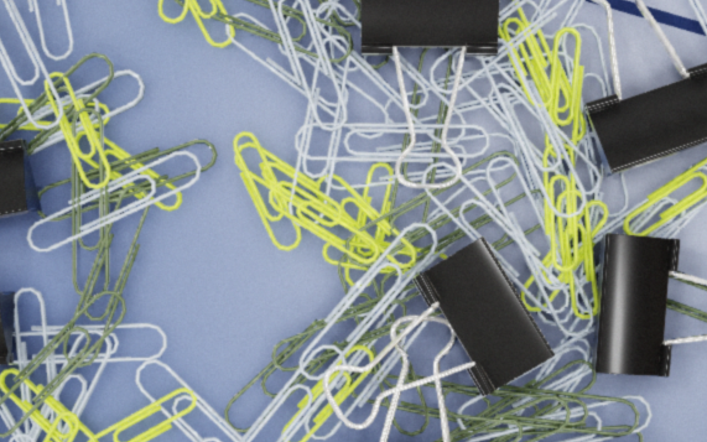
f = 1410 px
the surface at (488, 227) distance to camera: 34 cm.
the surface at (691, 405) depth (from camera): 33 cm.
est. distance the surface at (61, 396) to the surface at (498, 20): 14 cm.
viewer distance to the surface at (529, 124): 34 cm.
depth of the surface at (13, 218): 35 cm.
camera depth of the surface at (61, 396): 35 cm.
viewer distance to the surface at (498, 20): 33 cm.
